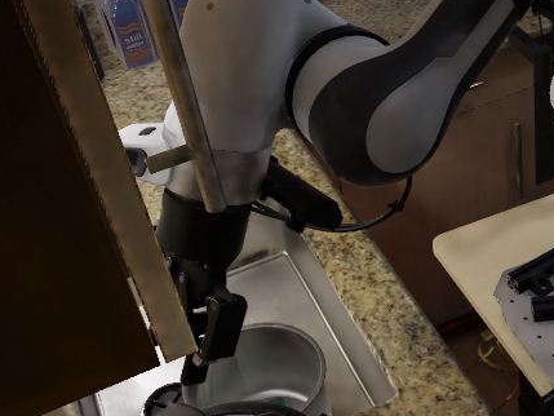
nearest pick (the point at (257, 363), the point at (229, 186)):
The point at (229, 186).
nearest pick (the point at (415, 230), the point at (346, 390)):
The point at (346, 390).
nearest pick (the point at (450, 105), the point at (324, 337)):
The point at (450, 105).
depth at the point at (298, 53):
72 cm.
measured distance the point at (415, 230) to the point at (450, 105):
138 cm.
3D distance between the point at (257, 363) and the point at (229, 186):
70 cm.
